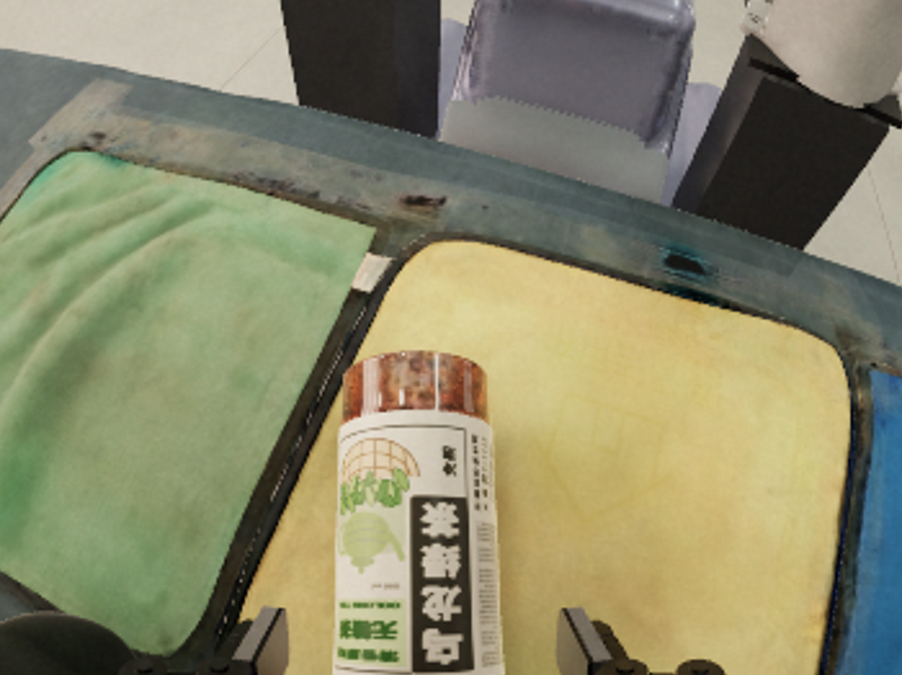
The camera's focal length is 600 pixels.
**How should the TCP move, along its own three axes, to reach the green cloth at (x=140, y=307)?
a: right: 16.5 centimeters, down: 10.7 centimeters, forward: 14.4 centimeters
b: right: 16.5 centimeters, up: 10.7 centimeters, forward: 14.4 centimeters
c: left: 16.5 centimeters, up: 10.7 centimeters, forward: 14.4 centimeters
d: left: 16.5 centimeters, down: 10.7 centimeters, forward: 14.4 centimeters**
c

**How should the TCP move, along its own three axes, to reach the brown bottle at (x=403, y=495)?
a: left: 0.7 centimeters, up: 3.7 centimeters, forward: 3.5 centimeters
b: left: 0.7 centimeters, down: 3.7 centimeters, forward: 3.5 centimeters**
a

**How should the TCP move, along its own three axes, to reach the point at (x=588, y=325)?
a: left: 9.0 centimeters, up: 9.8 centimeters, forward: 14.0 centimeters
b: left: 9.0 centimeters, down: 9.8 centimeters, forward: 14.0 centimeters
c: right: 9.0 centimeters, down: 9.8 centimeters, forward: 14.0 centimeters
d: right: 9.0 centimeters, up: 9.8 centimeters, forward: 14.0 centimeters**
d

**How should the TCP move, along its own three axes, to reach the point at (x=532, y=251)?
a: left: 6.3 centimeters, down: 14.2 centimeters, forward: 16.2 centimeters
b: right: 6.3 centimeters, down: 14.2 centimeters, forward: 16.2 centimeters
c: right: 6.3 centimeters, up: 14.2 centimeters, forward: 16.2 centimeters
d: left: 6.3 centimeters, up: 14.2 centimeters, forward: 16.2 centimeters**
c

